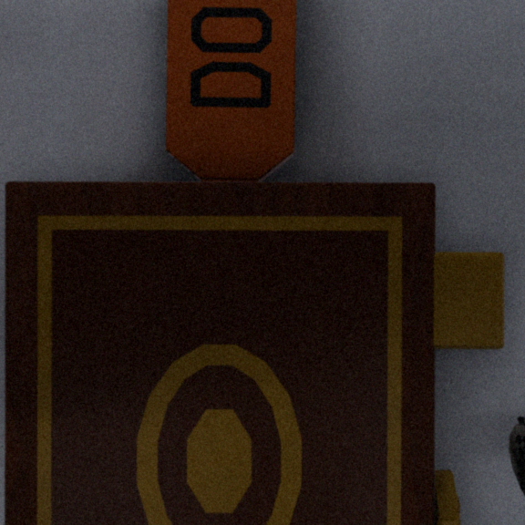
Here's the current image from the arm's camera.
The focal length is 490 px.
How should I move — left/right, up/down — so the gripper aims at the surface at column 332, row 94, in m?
0.021 to the right, then 0.038 up
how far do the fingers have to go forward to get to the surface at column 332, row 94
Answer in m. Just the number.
0.039
